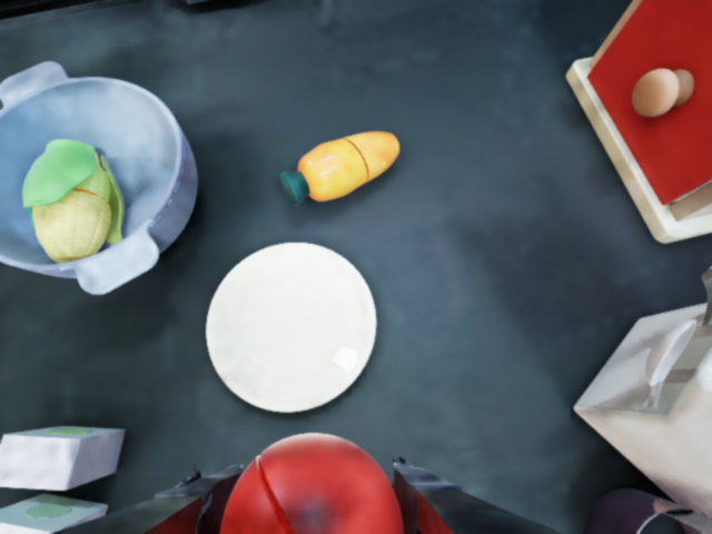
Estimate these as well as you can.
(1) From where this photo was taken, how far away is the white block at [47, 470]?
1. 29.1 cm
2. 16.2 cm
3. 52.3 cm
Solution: 2. 16.2 cm
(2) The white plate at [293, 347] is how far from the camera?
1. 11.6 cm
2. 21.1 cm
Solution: 2. 21.1 cm
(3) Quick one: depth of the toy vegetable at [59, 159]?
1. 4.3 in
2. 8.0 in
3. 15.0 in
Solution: 2. 8.0 in
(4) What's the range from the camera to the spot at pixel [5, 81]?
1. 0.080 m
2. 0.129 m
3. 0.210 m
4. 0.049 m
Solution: 3. 0.210 m
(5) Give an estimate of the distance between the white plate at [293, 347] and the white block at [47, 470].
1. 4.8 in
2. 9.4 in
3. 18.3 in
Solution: 1. 4.8 in
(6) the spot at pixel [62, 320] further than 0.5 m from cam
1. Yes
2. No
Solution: 2. No
